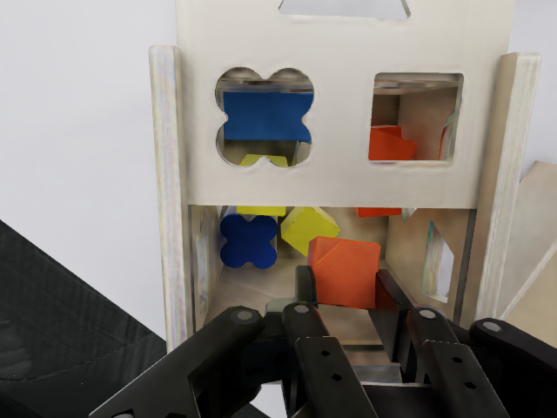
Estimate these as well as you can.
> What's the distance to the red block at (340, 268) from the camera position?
16.0 cm
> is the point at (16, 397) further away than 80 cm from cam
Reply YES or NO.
YES
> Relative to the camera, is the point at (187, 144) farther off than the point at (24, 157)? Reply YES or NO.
NO
